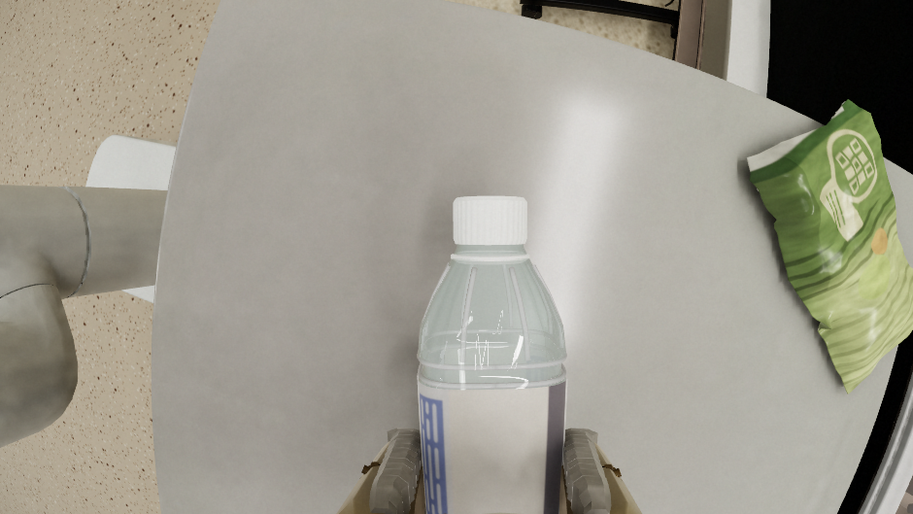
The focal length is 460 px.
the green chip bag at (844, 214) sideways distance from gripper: 9 inches to the right.
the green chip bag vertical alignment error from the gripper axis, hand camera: 5 inches up.
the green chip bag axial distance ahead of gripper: 2 inches.
